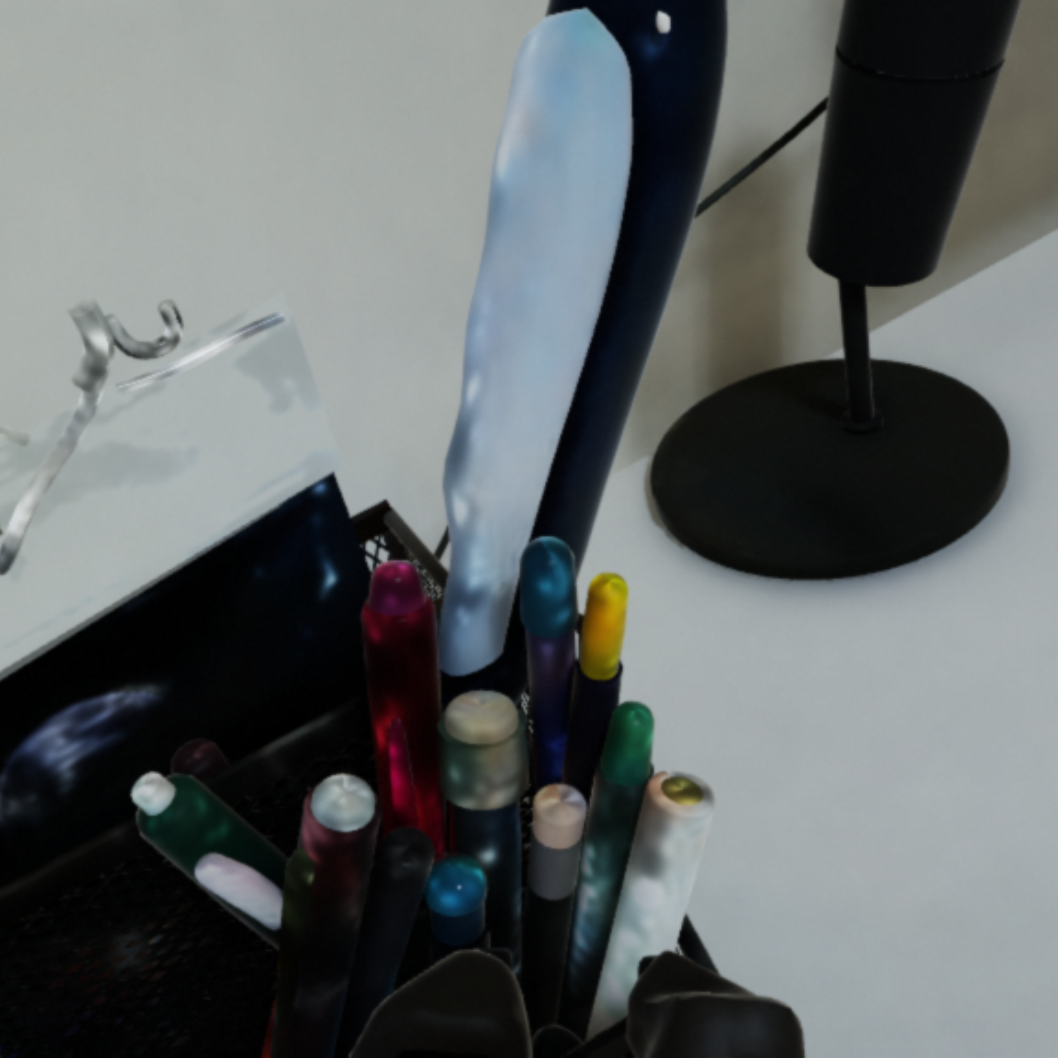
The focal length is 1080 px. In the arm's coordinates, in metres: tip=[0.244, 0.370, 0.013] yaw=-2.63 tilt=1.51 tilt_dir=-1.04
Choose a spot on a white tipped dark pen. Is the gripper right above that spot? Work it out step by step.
White tipped dark pen: pixel (300, 1018)
Spot straight below the gripper: below the image
Offset right in the image ~ -0.036 m
Offset up in the image ~ 0.011 m
Image right, in the arm's axes = (cos(yaw), sin(yaw)) = (cos(-2.63), sin(-2.63)) = (-0.872, -0.490)
Image up, in the arm's axes = (-sin(yaw), cos(yaw)) = (0.490, -0.872)
Move = offset right * image right + offset up * image up = -0.036 * (-0.872, -0.490) + 0.011 * (0.490, -0.872) = (0.037, 0.008) m
Goal = tip + move = (0.244, 0.370) + (0.037, 0.008) = (0.281, 0.378) m
Length of the move = sqrt(0.037**2 + 0.008**2) = 0.038 m
Lined up (within 0.02 m)? 0.038 >= 0.02, so no
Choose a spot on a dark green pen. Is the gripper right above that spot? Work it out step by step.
Dark green pen: pixel (228, 877)
Spot straight below the gripper: below the image
Offset right in the image ~ -0.038 m
Offset up in the image ~ 0.017 m
Image right, in the arm's axes = (cos(yaw), sin(yaw)) = (cos(-2.63), sin(-2.63)) = (-0.872, -0.490)
Image up, in the arm's axes = (-sin(yaw), cos(yaw)) = (0.490, -0.872)
Move = offset right * image right + offset up * image up = -0.038 * (-0.872, -0.490) + 0.017 * (0.490, -0.872) = (0.041, 0.004) m
Goal = tip + move = (0.244, 0.370) + (0.041, 0.004) = (0.285, 0.374) m
Length of the move = sqrt(0.041**2 + 0.004**2) = 0.041 m
Lined up (within 0.02 m)? 0.041 >= 0.02, so no
